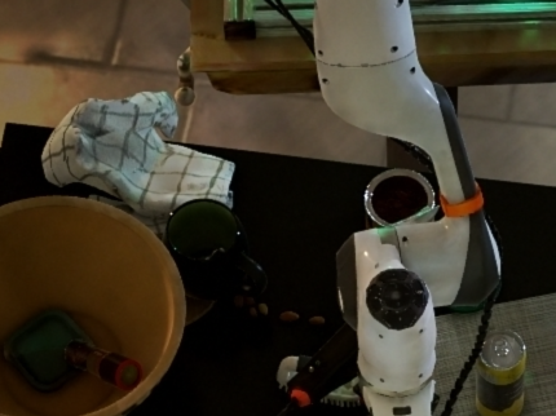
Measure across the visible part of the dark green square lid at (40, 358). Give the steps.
Physical span ~ 9.4 cm
Edges: (20, 377), (77, 325)
Apparent span = sqrt((77 - 20)**2 + (377 - 325)**2) = 77 px
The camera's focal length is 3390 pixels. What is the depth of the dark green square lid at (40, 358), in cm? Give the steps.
Distance from the camera = focal length * physical span / apparent span = 3390 * 9.4 / 77 = 413.8 cm
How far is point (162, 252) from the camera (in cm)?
397.1
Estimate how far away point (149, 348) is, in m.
4.016
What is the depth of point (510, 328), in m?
4.104
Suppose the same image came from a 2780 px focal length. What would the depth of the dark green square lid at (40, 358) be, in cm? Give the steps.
Distance from the camera = focal length * physical span / apparent span = 2780 * 9.4 / 77 = 339.4 cm
